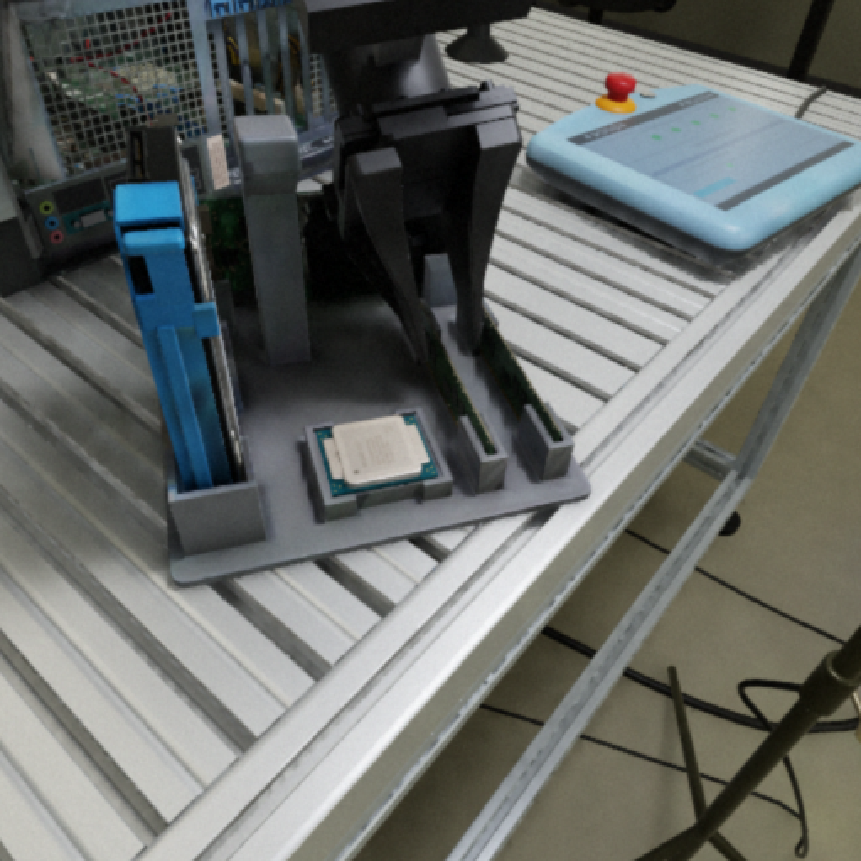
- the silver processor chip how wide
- It measures about 5.2 cm.
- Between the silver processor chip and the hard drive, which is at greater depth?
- That would be the silver processor chip.
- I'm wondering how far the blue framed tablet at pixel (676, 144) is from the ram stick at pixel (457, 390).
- Roughly 37.0 cm.
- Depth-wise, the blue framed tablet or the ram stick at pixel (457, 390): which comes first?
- Should be the ram stick.
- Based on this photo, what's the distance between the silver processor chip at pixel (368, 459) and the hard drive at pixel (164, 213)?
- Somewhere around 15.3 cm.
